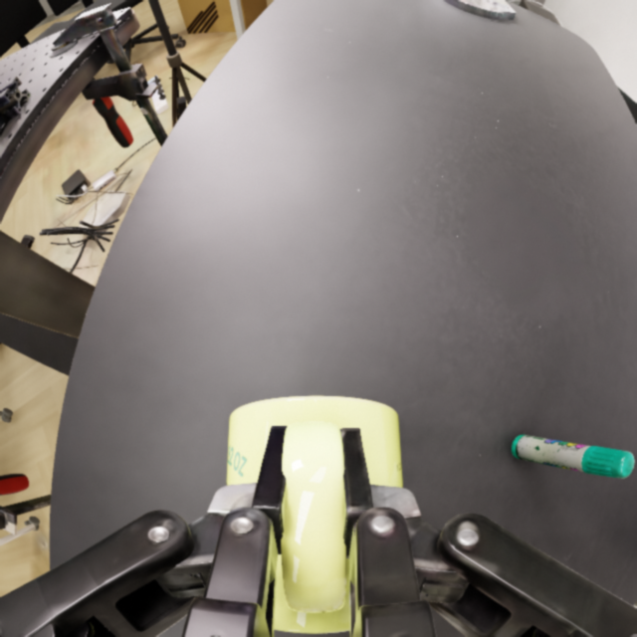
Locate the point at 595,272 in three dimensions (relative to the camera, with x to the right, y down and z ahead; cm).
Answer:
(29.0, -4.8, 25.9)

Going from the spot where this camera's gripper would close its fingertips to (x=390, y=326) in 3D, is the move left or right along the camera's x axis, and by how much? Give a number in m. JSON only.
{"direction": "right", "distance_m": 0.056}

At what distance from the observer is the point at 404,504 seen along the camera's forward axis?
0.238ft

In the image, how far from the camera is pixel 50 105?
193 mm

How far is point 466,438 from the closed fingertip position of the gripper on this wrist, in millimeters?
172

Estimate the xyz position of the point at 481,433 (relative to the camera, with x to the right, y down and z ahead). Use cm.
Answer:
(12.7, 9.0, 22.7)

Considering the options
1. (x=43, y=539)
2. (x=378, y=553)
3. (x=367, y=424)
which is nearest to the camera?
(x=378, y=553)

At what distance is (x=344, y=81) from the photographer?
1.025ft

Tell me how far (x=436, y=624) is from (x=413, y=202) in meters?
0.377

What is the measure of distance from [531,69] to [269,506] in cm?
62.3

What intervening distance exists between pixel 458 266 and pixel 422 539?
238 millimetres

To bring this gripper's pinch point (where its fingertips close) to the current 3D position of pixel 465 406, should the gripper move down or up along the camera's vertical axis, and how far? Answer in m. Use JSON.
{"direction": "down", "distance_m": 0.022}

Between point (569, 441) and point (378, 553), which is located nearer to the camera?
point (378, 553)

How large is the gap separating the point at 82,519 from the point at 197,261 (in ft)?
0.856

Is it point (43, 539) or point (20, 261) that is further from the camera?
point (43, 539)

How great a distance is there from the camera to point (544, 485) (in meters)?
0.214

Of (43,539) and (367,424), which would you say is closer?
(367,424)

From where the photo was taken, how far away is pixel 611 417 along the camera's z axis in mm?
224

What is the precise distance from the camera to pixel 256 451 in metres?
0.122

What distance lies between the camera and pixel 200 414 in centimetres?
23.2

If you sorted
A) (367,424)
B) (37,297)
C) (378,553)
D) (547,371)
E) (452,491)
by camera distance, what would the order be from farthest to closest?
(37,297) > (547,371) > (452,491) > (367,424) > (378,553)

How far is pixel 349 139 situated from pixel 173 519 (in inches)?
12.71

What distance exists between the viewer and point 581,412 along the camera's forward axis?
0.227 metres

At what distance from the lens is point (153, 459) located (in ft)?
0.730

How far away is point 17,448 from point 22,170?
4.547 ft

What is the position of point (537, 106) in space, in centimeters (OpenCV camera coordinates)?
(29.8, -28.7, 31.5)

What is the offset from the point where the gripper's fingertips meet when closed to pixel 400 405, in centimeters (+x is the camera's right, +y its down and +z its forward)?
(6.2, 1.8, 12.6)
